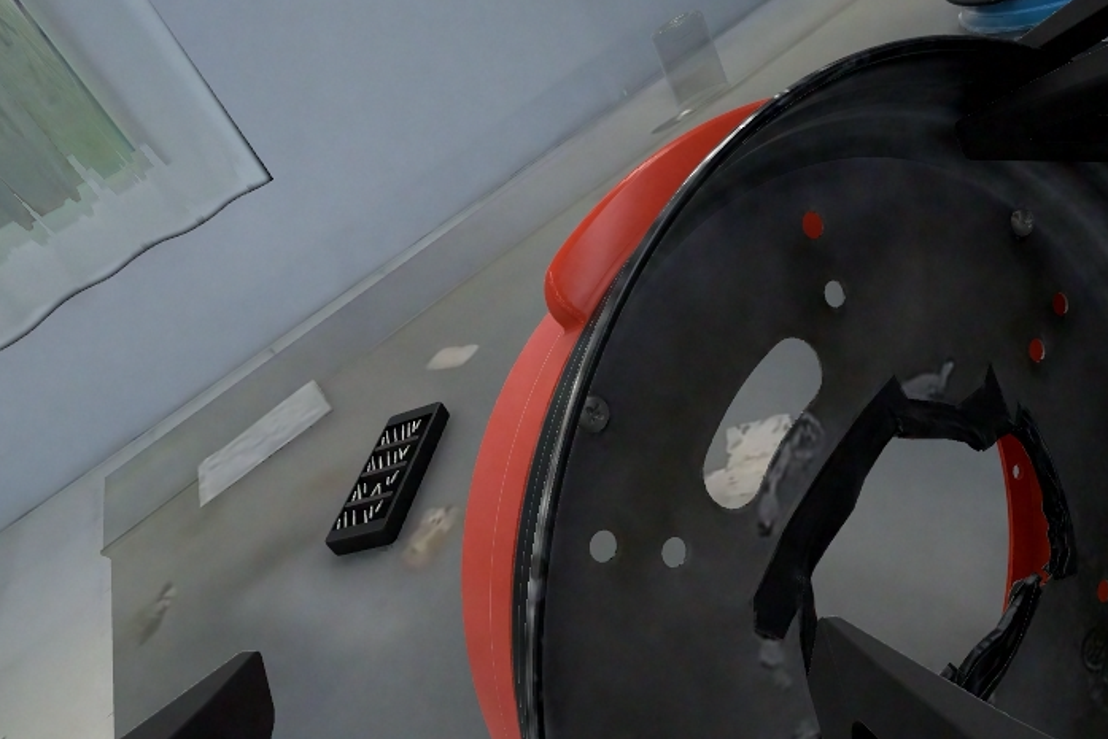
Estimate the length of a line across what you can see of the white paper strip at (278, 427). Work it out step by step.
True size ≈ 15.8 cm
Edge pixels: (198, 487), (324, 394)
Size in pixels = √((324 − 198)² + (487 − 394)²) = 157 px
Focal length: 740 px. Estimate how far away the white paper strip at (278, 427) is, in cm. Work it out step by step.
Distance from the camera = focal length × true size / size in pixels = 740 × 15.8 / 157 = 74.5 cm
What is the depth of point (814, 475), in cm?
17.2
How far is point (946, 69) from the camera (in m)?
0.159
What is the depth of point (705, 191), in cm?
15.7
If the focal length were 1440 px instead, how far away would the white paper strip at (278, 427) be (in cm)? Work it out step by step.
Distance from the camera = focal length × true size / size in pixels = 1440 × 15.8 / 157 = 144.9 cm
